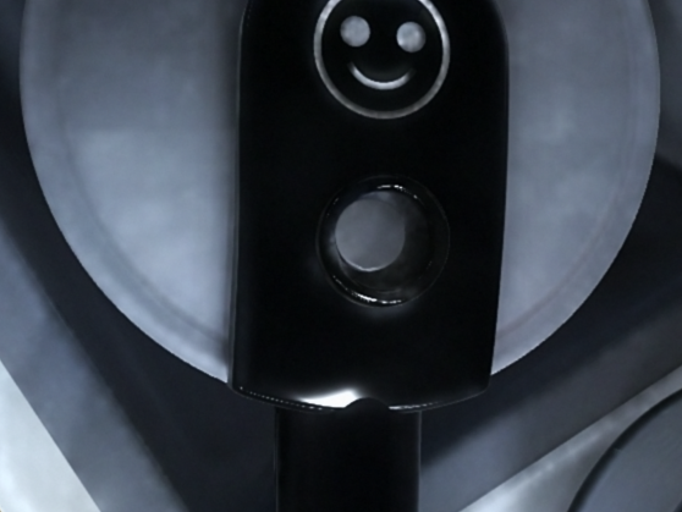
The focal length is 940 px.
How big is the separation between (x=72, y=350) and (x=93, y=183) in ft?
0.128

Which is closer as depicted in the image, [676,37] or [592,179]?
[592,179]

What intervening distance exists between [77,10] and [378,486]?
0.106 meters

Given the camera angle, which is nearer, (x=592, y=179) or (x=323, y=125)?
(x=323, y=125)

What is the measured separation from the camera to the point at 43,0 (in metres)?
0.176

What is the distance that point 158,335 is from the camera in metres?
0.177

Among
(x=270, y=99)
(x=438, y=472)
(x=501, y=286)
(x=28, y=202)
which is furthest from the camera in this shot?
(x=28, y=202)

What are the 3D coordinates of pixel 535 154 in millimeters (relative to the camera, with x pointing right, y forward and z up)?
(38, 190, 20)

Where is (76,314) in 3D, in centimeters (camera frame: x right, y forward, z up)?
(-6.0, 21.0, -1.3)

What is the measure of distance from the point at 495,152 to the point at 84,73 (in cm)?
7.8

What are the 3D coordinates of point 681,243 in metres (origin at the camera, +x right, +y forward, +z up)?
(0.088, 0.248, 0.003)

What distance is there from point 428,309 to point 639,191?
5.8cm

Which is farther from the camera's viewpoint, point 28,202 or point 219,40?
point 28,202

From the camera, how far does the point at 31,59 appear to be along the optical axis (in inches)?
6.90

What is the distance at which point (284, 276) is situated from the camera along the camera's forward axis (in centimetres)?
16.9

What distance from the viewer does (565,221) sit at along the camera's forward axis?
19.4 cm

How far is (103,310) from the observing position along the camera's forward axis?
254mm

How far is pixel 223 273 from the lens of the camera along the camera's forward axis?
17.7cm

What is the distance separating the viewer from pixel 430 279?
17.0 centimetres

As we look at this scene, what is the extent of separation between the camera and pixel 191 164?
175 millimetres

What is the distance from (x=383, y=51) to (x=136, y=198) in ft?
0.173

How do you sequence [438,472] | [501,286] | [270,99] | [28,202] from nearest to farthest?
[270,99] → [501,286] → [438,472] → [28,202]

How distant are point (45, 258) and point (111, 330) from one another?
0.039 m
